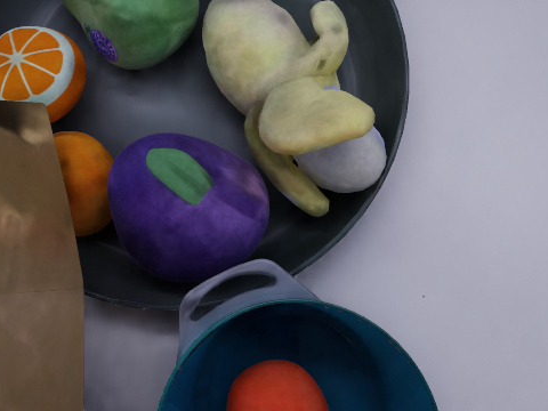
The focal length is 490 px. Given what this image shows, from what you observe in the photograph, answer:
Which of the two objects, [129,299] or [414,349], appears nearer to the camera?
[129,299]

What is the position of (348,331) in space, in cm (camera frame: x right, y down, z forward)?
(4.1, 6.9, 27.1)

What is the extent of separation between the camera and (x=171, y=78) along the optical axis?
290mm

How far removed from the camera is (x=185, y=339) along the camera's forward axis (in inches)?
7.73

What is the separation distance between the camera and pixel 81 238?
0.273m

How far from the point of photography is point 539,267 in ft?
0.941

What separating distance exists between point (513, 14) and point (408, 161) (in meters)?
0.114

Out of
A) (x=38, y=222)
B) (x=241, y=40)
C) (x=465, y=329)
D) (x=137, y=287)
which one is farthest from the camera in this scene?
(x=465, y=329)

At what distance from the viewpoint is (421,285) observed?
28.3 cm

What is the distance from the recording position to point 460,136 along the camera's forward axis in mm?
297

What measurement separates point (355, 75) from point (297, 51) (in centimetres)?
6.2

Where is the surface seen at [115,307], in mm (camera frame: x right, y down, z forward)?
(-91, 59, 276)

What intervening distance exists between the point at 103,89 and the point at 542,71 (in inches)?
10.39

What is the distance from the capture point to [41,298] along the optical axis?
0.179 metres

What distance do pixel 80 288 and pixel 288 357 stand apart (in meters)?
0.129

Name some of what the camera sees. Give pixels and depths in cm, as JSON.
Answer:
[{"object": "purple toy food", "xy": [198, 223], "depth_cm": 21.5}]

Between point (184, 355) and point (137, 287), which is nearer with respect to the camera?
point (184, 355)

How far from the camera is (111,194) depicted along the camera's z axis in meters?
0.223
